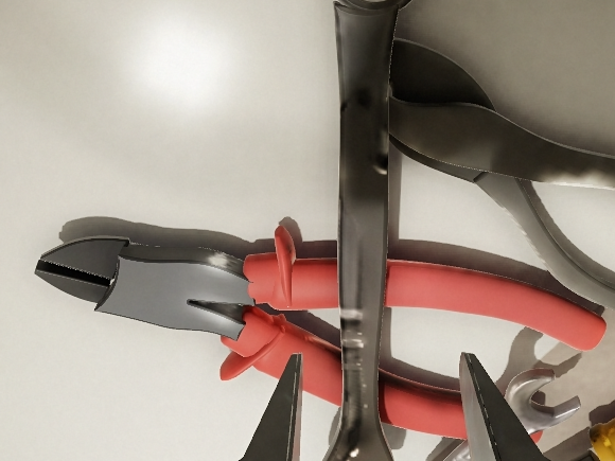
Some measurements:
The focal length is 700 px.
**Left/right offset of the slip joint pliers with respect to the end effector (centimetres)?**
Right 1.4 centimetres

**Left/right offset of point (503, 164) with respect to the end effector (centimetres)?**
Right 3.3 centimetres

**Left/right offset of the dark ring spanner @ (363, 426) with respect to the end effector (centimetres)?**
Left 0.1 centimetres

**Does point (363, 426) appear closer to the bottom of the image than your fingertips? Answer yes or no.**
Yes

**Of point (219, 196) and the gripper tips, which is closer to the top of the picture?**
Point (219, 196)

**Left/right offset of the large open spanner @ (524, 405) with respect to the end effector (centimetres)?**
Right 4.4 centimetres

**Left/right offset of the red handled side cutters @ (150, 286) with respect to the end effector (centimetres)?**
Left 5.8 centimetres

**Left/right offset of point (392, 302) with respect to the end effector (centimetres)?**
Right 0.7 centimetres

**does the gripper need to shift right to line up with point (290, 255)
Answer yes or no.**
No

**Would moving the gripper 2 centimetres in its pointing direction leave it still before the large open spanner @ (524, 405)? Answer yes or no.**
Yes

